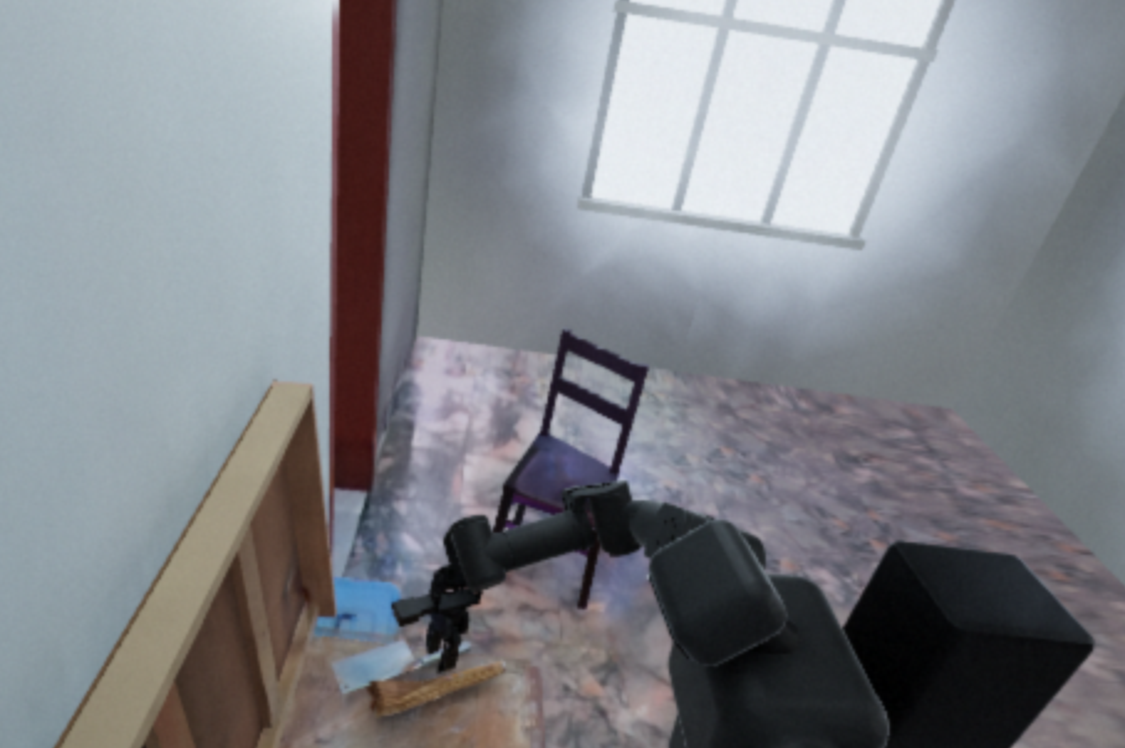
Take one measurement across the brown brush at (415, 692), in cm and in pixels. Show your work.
Actual span ≈ 23.9 cm
Edge pixels: (371, 700), (482, 682)
Span in the image = √((482 - 371)² + (700 - 682)²) = 112 px
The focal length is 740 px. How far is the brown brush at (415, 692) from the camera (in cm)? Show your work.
Distance = focal length × actual span / span in the image = 740 × 23.9 / 112 = 157.9 cm
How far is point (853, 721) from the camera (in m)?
0.755
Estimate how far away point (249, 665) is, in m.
1.245
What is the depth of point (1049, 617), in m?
0.774
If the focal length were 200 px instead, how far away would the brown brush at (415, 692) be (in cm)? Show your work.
Distance = focal length × actual span / span in the image = 200 × 23.9 / 112 = 42.7 cm
